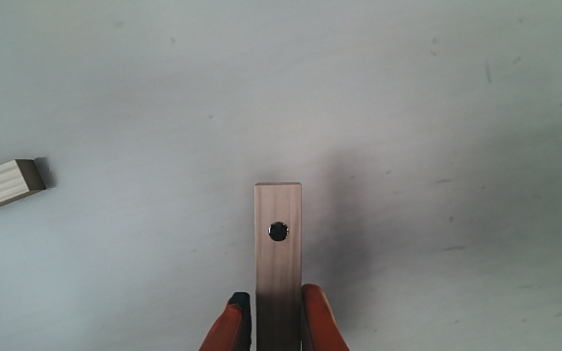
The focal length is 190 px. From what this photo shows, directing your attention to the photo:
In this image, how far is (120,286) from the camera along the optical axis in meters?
0.110

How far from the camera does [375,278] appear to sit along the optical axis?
112 millimetres

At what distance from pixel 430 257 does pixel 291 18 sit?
0.161m

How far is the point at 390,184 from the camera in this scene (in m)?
0.109

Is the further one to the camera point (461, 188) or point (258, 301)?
point (461, 188)

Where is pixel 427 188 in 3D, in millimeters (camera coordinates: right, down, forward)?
(87, 7, 109)

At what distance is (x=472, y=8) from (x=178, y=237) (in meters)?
0.213

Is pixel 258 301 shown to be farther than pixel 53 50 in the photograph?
No

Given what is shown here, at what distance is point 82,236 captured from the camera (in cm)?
10.8

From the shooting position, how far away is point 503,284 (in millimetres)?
113

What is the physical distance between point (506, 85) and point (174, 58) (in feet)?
0.625

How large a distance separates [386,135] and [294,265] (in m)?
0.088

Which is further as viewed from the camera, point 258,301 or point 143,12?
point 143,12

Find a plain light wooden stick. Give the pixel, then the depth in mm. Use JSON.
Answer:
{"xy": [5, 179], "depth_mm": 98}

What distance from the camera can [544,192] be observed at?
11.0 centimetres

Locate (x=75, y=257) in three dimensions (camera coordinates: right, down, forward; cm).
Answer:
(-11.7, 4.7, 10.9)

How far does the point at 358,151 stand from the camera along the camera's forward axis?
0.107 meters

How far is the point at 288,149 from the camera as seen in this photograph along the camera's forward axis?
10.7cm
